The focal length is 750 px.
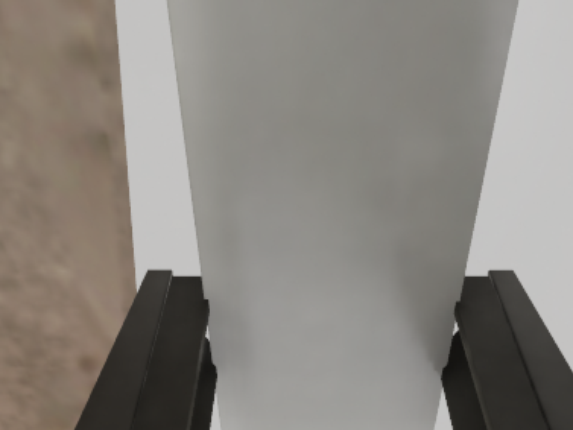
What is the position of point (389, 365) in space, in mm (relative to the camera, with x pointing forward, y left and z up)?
(142, -20, -29)

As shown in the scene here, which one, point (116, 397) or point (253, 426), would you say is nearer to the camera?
point (116, 397)

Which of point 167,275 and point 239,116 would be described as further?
point 167,275

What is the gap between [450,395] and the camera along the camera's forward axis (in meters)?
0.14

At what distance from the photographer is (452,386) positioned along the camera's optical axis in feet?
0.45

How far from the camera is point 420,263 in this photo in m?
0.12

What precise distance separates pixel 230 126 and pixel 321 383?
60 millimetres

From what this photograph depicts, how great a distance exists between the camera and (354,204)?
0.12 m

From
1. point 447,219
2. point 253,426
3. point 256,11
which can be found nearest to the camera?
point 256,11

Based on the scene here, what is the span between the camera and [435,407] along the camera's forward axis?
0.491ft

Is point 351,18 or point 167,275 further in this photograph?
point 167,275

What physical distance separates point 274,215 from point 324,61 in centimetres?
2.8

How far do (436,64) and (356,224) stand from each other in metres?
0.03

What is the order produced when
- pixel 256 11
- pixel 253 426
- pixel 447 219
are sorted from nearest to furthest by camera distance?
pixel 256 11, pixel 447 219, pixel 253 426

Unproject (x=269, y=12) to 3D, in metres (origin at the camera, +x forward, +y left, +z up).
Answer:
(0.099, 0.002, 0.026)

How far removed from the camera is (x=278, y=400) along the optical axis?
5.88 inches

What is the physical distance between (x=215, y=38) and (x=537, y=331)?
0.227ft

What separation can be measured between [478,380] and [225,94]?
5.7 centimetres

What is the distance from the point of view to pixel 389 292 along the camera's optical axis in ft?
0.43

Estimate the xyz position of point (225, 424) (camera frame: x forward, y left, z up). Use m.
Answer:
(0.155, 0.013, -0.044)

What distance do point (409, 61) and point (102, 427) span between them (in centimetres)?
6.6

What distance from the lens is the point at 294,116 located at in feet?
0.36

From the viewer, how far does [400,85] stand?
105 mm
